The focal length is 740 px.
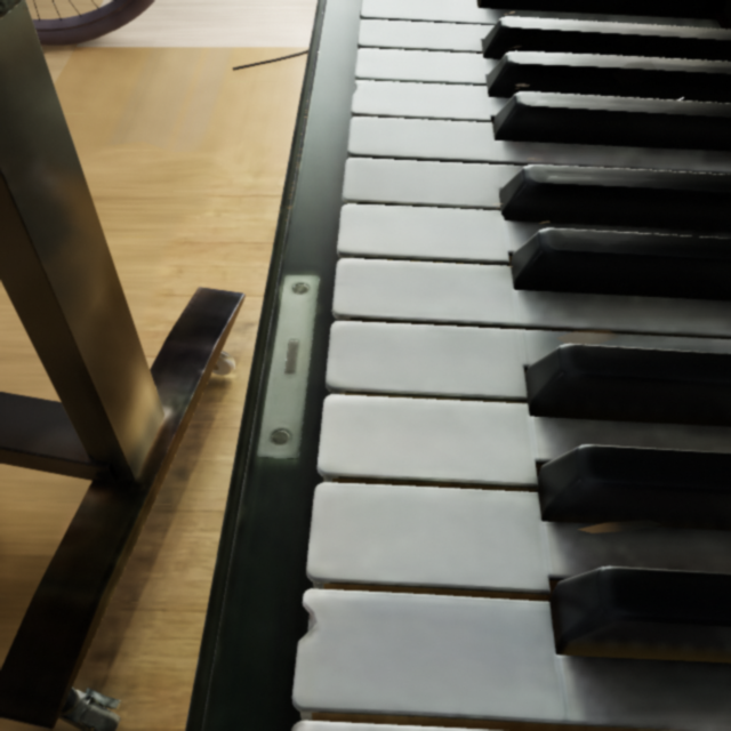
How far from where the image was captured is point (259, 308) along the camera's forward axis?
124.8cm

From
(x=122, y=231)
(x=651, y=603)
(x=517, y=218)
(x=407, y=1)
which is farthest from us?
(x=122, y=231)

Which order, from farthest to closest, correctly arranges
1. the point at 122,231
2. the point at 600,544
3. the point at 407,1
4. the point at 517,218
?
the point at 122,231
the point at 407,1
the point at 517,218
the point at 600,544

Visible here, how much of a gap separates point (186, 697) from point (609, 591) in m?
0.833

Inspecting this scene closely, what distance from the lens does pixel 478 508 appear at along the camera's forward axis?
15.5 centimetres

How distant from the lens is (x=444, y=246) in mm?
208

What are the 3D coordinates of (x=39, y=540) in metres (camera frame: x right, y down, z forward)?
(-0.433, 0.233, 0.981)

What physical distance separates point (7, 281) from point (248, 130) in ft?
3.367

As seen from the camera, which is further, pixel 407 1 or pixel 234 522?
pixel 407 1

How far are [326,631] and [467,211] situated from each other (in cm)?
13.0

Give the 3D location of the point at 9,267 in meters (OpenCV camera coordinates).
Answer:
(-0.313, -0.086, 0.650)

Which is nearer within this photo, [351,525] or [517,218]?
[351,525]

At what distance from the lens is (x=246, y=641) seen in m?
0.158

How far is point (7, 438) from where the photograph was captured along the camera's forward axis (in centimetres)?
89.6

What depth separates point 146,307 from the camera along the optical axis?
4.118 feet

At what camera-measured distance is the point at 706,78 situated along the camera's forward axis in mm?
254

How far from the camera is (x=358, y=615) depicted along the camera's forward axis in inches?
5.51

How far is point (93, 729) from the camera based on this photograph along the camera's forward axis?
31.49 inches

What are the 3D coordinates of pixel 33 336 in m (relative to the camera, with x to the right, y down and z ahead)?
(-0.322, -0.028, 0.718)

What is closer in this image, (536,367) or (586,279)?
(536,367)

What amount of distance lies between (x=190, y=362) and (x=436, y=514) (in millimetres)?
902

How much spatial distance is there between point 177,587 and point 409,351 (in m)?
0.842

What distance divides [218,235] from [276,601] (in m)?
1.269
